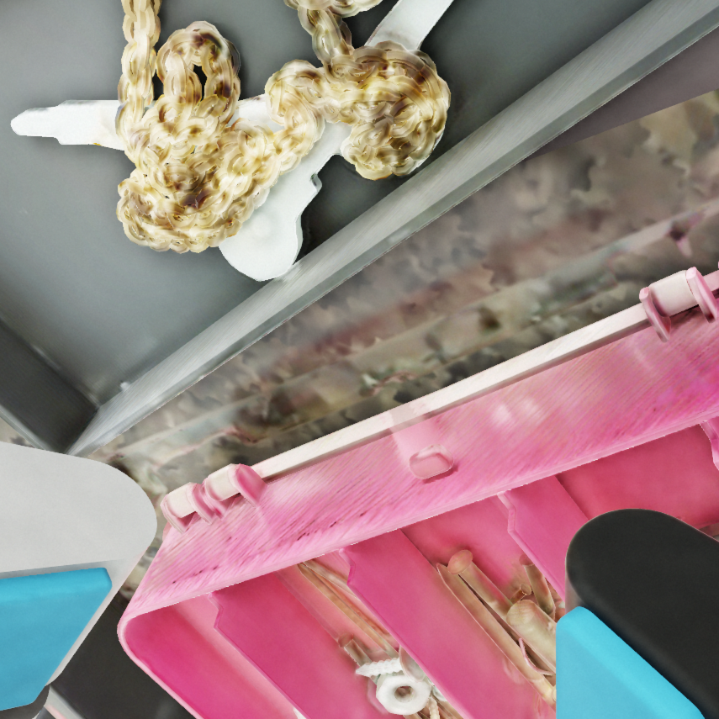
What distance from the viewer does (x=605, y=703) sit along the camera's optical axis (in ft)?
0.312

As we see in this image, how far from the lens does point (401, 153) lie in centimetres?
15.7

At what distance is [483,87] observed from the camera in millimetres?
155

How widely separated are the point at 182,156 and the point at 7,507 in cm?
8.6

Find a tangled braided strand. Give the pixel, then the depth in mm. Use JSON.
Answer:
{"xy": [382, 144], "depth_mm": 152}

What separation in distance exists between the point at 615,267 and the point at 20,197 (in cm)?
11.8

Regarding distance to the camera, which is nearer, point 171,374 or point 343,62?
point 343,62

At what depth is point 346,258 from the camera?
161mm

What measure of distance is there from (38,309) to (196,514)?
57 mm

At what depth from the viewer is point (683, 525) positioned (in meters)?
0.102

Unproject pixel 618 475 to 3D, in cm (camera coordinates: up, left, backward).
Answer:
(-2.0, -4.4, -16.3)

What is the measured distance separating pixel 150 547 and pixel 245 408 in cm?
6.5

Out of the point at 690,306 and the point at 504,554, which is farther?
the point at 504,554

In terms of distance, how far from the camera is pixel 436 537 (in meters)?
0.184

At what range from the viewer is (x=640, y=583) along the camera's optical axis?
9.7 centimetres

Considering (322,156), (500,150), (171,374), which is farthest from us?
(171,374)

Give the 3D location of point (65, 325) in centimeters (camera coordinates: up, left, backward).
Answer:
(0.8, 6.5, -21.4)

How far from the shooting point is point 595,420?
0.147 meters

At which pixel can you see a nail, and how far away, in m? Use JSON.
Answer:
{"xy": [499, 604], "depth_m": 0.184}
